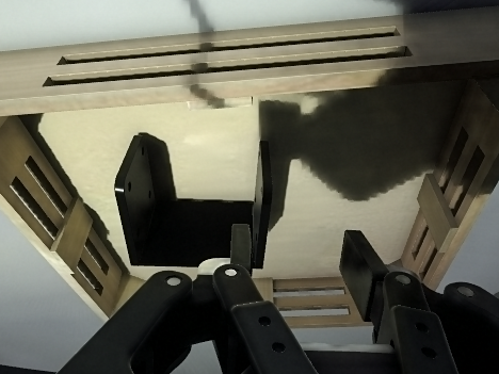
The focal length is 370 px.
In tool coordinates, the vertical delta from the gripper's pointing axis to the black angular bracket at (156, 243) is 4.4 cm down.
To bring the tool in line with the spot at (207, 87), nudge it left.
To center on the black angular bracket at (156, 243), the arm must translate left.
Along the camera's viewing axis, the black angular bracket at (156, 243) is 26.2 cm out.
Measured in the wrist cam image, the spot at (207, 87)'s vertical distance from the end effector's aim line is 6.8 cm up.
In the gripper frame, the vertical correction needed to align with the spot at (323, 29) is 9.4 cm up.
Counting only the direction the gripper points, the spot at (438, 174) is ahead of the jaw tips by 10.1 cm.
